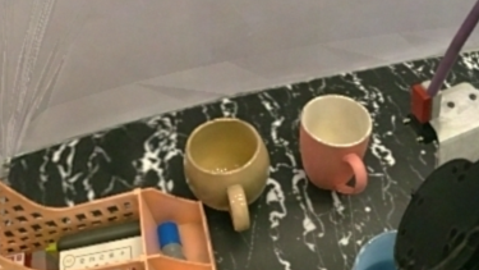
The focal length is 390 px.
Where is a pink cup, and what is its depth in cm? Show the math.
Position in the image: (321, 122)
Endpoints: (329, 189), (338, 96)
Span in the image = √((338 - 329)² + (189 - 96)²) = 93 px
Real span ≈ 11.7 cm
Distance from the camera = focal length · real span / span in the image = 390 · 11.7 / 93 = 49.1 cm
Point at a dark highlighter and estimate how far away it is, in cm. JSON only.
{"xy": [96, 237], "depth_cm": 43.5}
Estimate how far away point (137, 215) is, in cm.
45.0
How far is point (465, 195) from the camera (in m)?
0.140
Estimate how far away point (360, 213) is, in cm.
48.6
